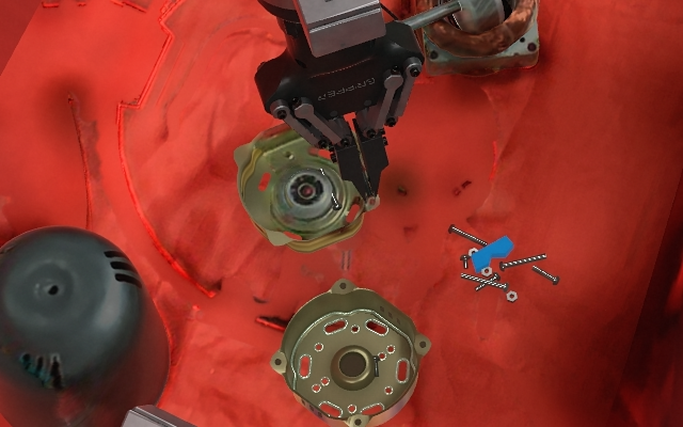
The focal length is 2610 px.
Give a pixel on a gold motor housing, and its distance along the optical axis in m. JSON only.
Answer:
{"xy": [290, 203], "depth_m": 1.582}

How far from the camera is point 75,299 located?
1.456 m

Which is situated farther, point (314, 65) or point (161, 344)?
point (161, 344)

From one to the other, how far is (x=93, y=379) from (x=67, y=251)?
0.241 ft

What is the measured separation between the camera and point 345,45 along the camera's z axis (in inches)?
51.66

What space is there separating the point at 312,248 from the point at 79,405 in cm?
17.9

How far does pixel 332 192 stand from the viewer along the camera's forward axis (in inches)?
62.44

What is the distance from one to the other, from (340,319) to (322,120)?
0.156m

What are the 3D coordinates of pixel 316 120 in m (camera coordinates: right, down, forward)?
(-0.014, -0.052, 1.449)

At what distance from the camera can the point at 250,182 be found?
1.597 meters

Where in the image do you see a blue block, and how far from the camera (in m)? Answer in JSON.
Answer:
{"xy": [502, 246], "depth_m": 1.563}

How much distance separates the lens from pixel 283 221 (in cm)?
158.7

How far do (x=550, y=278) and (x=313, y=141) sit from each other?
188mm

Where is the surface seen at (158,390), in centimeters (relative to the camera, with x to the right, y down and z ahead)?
(-10.8, 10.4, 153.9)

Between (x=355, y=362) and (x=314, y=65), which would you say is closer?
(x=314, y=65)

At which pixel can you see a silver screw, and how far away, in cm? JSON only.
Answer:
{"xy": [463, 275], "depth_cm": 155.8}

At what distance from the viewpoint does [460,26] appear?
1.598 metres

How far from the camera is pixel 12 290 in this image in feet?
4.794

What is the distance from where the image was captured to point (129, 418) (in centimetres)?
106.0

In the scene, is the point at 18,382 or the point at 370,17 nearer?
the point at 370,17
